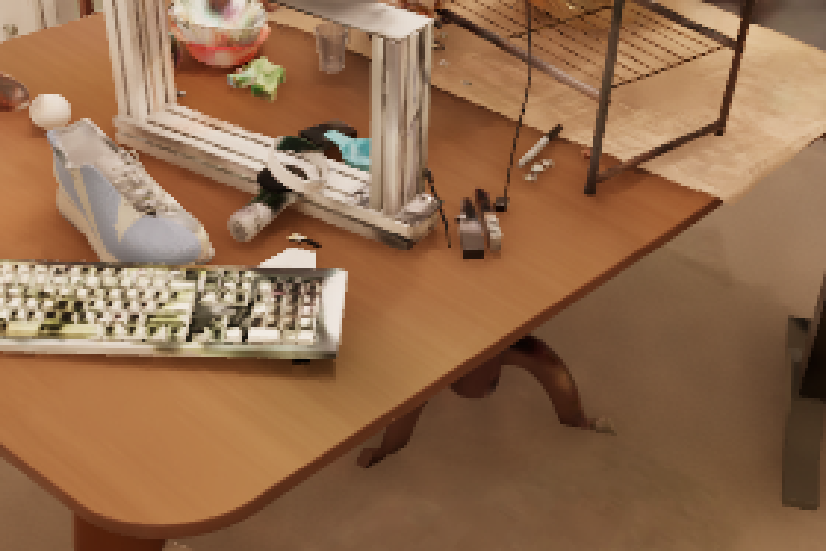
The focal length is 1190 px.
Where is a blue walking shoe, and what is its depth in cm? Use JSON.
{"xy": [101, 213], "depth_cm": 141.2}
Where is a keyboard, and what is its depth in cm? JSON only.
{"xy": [184, 296], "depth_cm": 134.3}
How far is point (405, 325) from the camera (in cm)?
140.5
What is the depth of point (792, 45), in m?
2.088
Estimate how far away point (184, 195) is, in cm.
157.0
